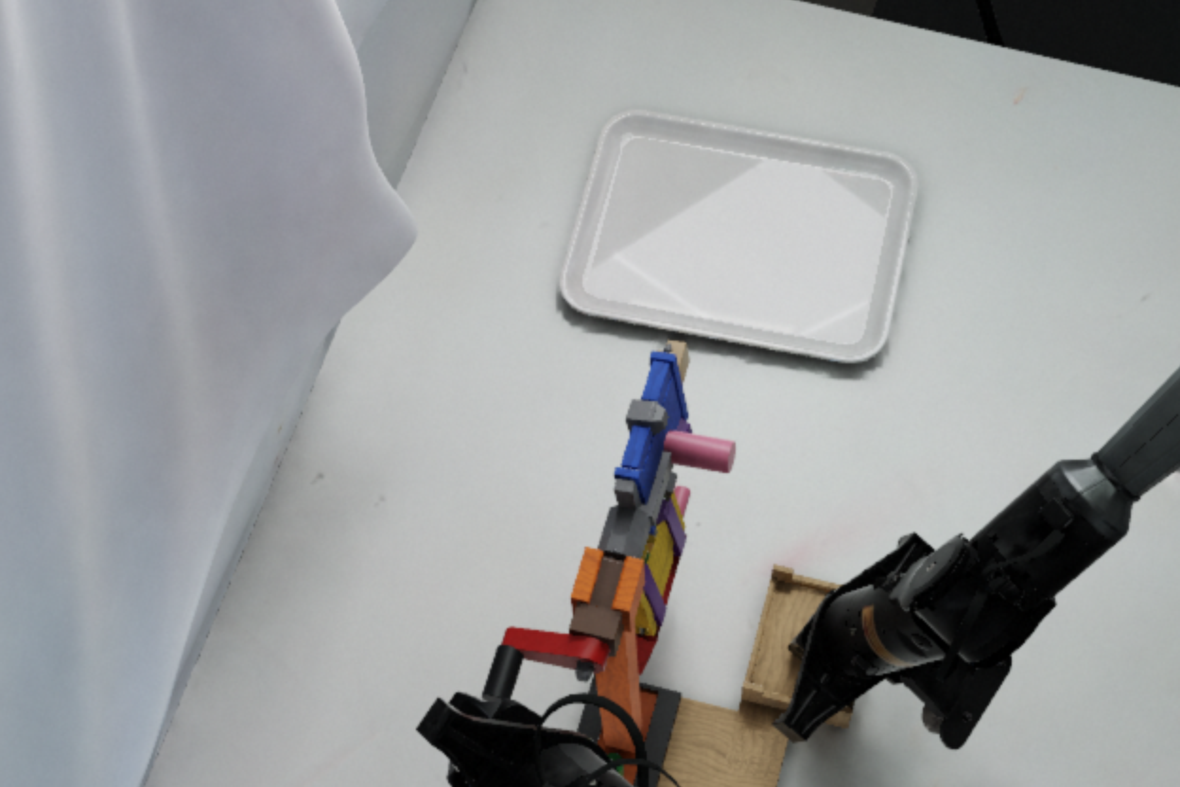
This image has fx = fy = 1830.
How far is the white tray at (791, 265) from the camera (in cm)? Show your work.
Real size ~ 26.0 cm
Edges: (580, 204), (903, 264)
Apparent size = sqrt((903 - 580)**2 + (264 - 204)**2) = 329 px
Depth = focal length * real size / apparent size = 1830 * 26.0 / 329 = 144.6 cm
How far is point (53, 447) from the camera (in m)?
0.947
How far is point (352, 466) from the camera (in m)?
1.390
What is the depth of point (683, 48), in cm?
152.8
